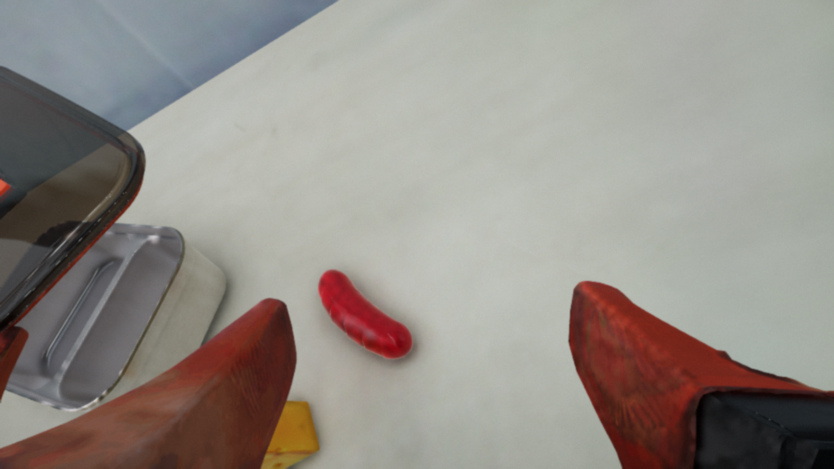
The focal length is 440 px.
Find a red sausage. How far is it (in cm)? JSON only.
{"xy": [355, 325], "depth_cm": 29.7}
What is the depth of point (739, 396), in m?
0.063
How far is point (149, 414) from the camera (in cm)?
6.8
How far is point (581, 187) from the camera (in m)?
0.320
